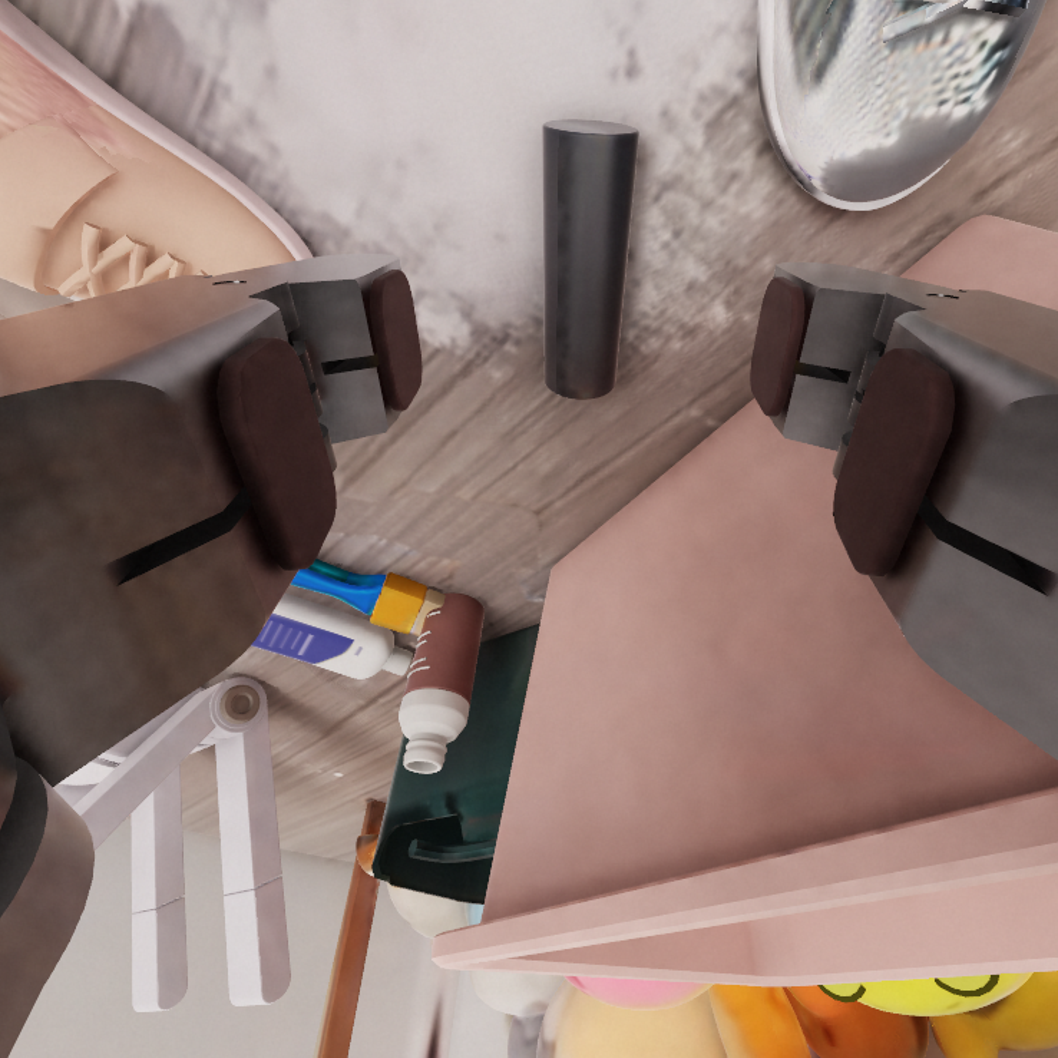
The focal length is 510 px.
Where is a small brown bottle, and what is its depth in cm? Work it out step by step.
Location: (448, 641)
Edges: (418, 642), (478, 652)
Apparent span = sqrt((478 - 418)**2 + (652 - 642)**2) = 61 px
Physical span ~ 3.7 cm
Depth = focal length * physical span / apparent span = 510 * 3.7 / 61 = 30.9 cm
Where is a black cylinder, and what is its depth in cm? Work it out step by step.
Location: (584, 228)
Edges: (543, 259), (627, 259)
Apparent span = 627 - 543 = 84 px
Physical span ~ 2.9 cm
Depth = focal length * physical span / apparent span = 510 * 2.9 / 84 = 17.6 cm
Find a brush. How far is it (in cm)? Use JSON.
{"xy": [386, 602], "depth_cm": 32.7}
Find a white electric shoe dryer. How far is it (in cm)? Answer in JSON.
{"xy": [251, 912], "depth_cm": 36.1}
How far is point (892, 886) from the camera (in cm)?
9.4
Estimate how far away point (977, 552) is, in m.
0.057
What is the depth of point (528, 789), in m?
0.216
